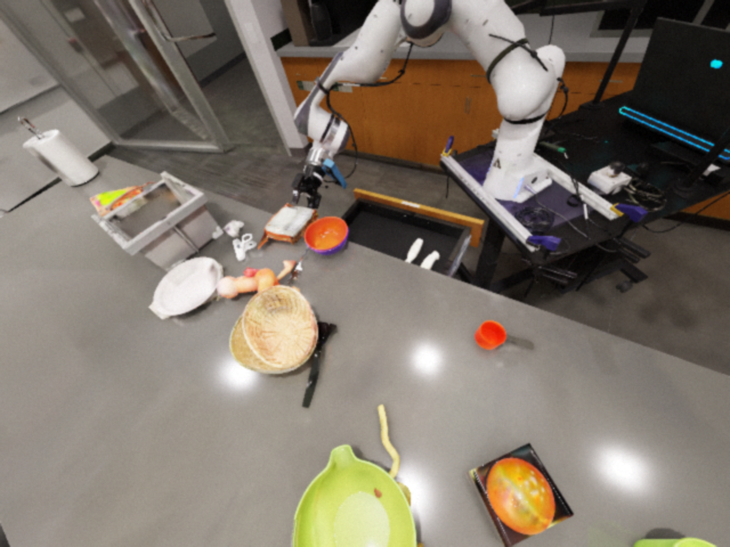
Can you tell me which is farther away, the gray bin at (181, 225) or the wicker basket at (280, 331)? gray bin
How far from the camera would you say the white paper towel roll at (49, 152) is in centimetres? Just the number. 131.7
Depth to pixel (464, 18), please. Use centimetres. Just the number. 68.5
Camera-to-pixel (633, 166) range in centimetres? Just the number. 96.3
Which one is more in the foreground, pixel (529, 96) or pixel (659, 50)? pixel (529, 96)
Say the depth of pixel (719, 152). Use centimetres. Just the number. 78.7
